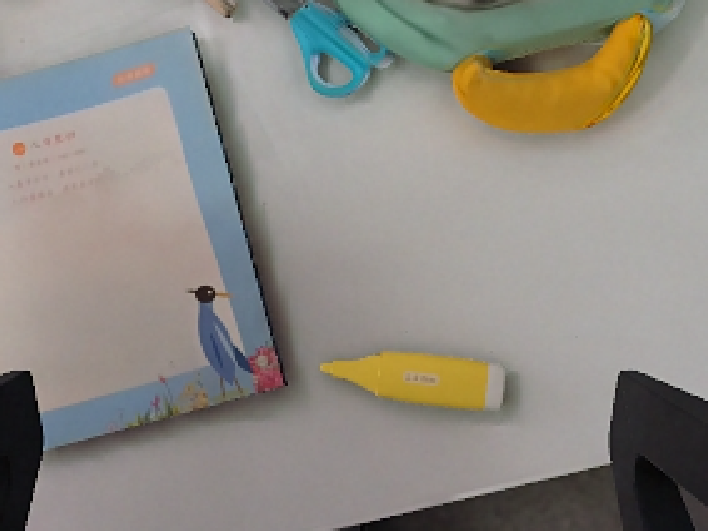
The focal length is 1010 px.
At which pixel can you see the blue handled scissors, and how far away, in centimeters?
(318, 38), 58.1 centimeters

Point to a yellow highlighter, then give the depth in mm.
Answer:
[454, 376], 548 mm

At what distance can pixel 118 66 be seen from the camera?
0.576 m

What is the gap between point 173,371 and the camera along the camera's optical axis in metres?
0.554

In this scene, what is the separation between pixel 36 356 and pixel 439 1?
0.293 m

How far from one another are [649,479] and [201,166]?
450 millimetres

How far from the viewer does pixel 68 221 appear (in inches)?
22.31

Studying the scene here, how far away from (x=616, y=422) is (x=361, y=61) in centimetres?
44.9

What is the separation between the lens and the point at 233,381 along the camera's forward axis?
0.551 m

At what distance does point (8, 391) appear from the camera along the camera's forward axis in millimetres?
142

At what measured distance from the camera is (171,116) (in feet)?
1.871

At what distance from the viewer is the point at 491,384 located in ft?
1.795

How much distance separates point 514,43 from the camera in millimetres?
558

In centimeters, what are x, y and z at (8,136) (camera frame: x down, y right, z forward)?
(-7.2, -19.3, 57.3)

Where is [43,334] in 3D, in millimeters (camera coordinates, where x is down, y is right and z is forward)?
(38, -172, 558)
